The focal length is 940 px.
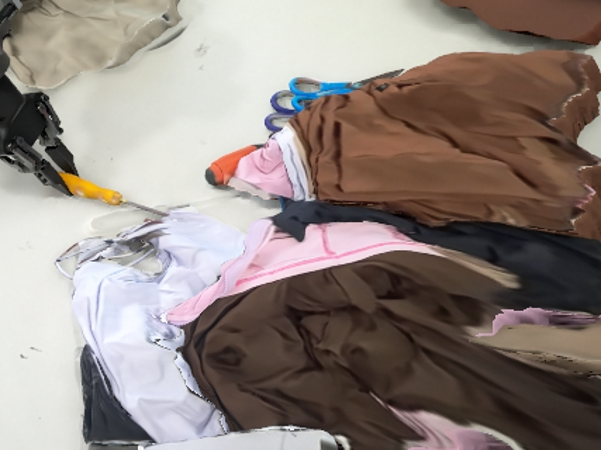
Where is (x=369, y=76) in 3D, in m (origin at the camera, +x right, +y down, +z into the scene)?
(0.095, -0.205, 1.289)

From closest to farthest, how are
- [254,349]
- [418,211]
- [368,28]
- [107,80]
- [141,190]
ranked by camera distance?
[254,349] < [418,211] < [141,190] < [107,80] < [368,28]

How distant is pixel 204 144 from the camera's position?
1.200 m

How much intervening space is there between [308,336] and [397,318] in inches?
3.73

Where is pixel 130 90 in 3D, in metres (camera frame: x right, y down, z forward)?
(-0.226, -0.178, 1.241)

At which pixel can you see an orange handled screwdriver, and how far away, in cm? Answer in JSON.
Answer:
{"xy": [227, 168], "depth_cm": 113.9}

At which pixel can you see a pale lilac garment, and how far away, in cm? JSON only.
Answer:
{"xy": [135, 348], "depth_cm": 95.9}

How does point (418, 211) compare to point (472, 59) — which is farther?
point (472, 59)

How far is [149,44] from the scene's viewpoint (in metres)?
1.292

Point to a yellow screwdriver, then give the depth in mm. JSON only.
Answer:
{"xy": [106, 196], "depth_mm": 1121}

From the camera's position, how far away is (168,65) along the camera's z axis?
1272mm

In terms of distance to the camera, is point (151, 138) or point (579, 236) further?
point (151, 138)

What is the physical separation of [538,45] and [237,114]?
457 mm

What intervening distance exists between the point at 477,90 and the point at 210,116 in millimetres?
346

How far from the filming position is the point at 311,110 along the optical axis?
1.105m

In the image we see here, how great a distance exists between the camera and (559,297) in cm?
102.2

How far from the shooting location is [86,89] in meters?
1.237

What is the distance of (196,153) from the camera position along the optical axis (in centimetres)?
119.0

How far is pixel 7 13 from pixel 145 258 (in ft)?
1.022

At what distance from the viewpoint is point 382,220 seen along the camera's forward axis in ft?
3.388
